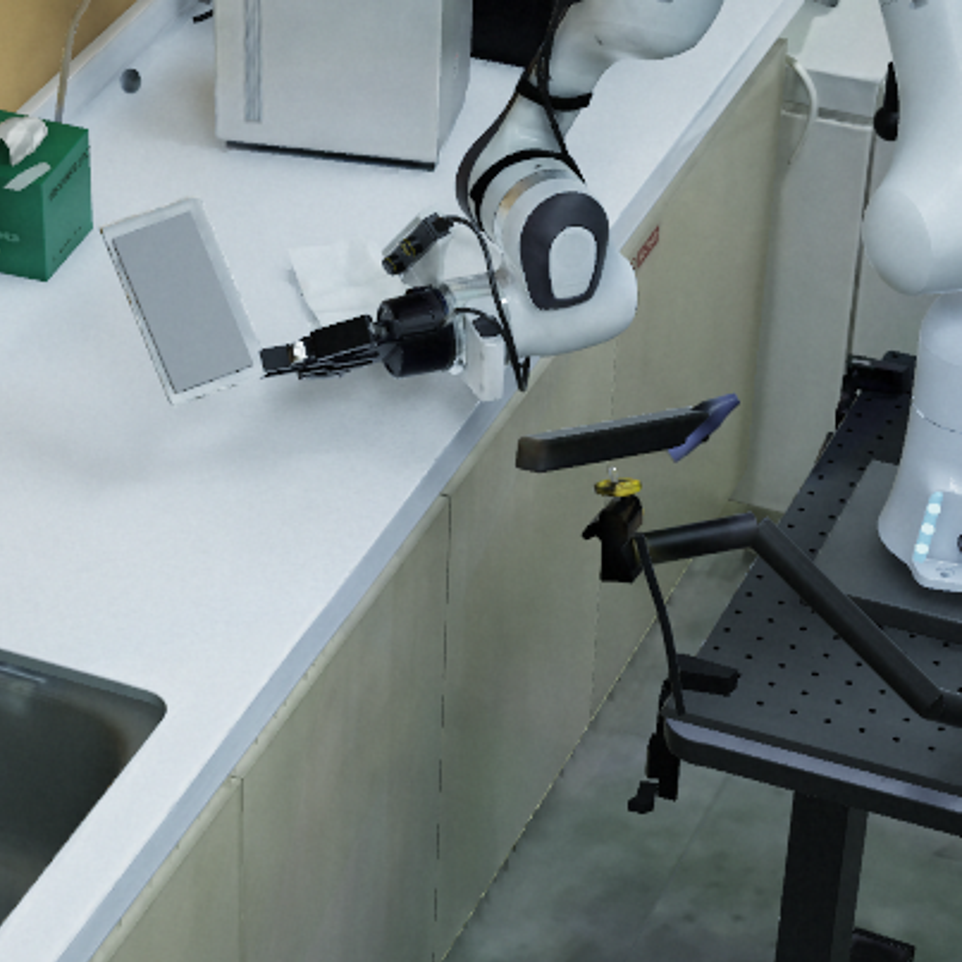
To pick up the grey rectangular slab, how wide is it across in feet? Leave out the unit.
0.3
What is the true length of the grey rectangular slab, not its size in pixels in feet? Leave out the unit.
0.6
